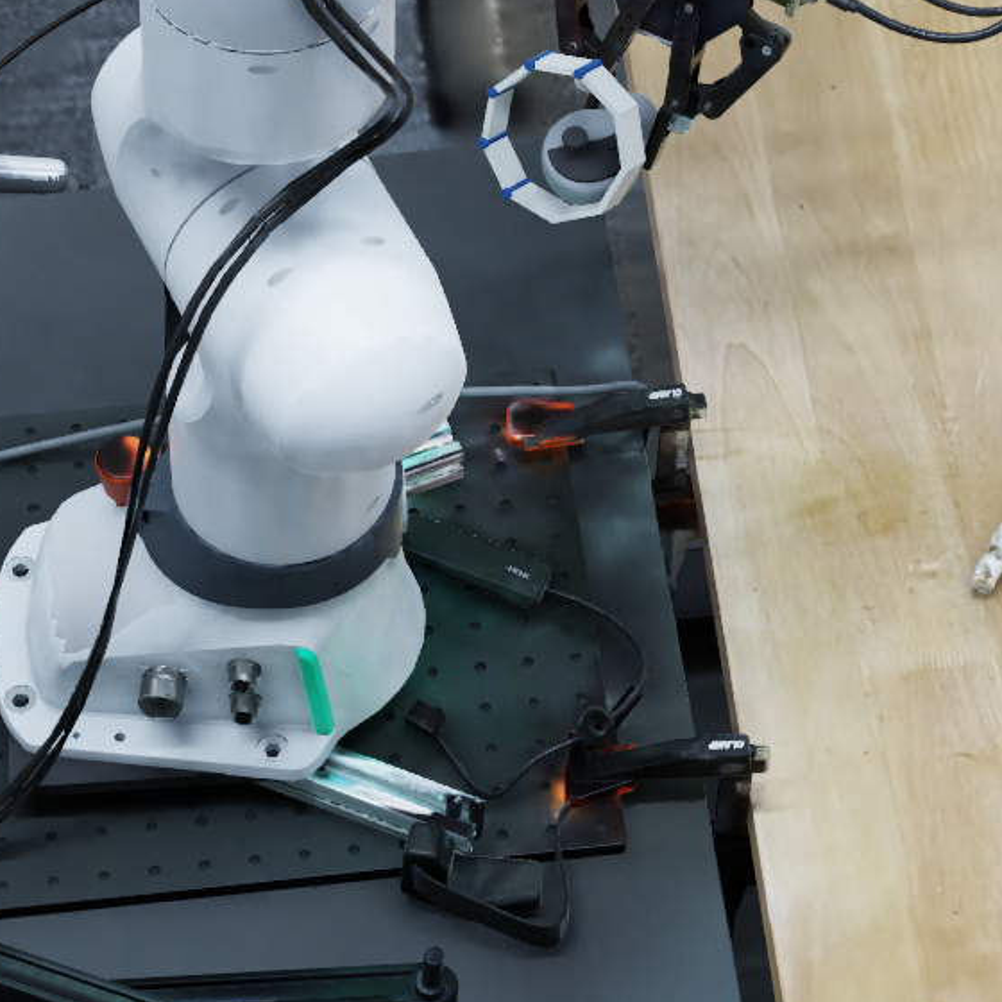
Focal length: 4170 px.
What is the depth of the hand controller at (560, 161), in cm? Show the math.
Real size ≈ 9.1 cm
Edge pixels: (550, 221), (579, 57)
Size in the image = √((579 − 550)² + (221 − 57)²) = 167 px
Distance from the camera = focal length × real size ÷ size in the image = 4170 × 9.1 ÷ 167 = 227.2 cm
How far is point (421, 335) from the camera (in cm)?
185.5
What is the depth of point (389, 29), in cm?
180.6
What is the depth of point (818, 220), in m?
2.450
